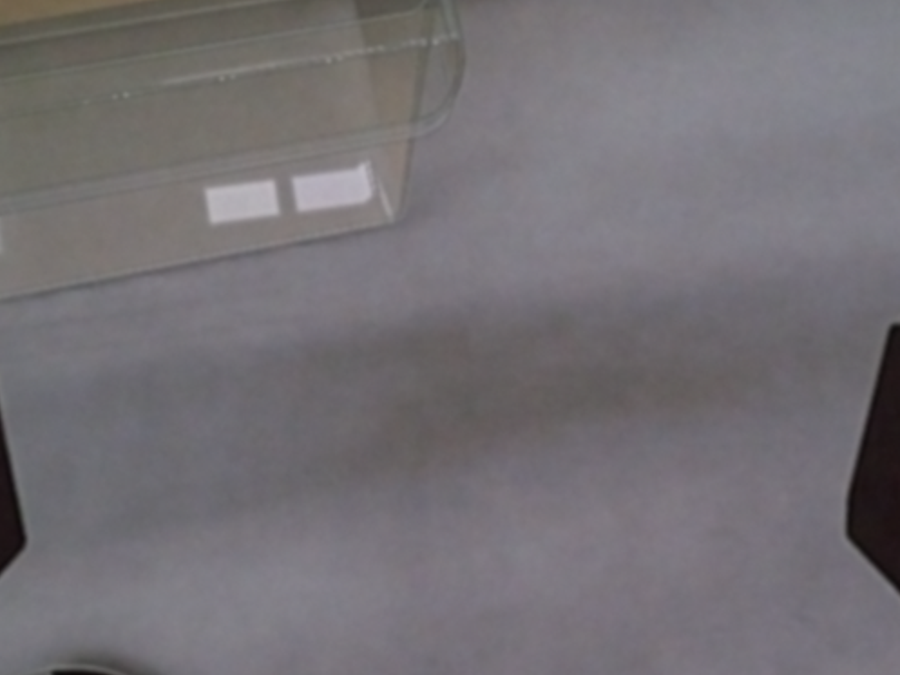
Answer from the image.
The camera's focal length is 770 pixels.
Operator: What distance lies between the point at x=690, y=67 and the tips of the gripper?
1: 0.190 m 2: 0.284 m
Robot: 1
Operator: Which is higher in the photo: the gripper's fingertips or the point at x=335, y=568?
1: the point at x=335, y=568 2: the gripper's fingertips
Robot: 2
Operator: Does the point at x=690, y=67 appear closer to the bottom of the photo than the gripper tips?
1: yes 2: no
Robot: 2
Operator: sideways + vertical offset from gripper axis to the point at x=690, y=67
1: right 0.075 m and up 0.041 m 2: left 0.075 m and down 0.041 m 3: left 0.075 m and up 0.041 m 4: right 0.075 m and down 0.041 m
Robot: 1
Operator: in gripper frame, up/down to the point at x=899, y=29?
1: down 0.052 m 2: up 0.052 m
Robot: 2
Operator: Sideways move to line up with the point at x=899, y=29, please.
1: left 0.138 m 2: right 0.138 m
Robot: 2
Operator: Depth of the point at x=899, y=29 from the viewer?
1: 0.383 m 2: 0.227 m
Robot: 2
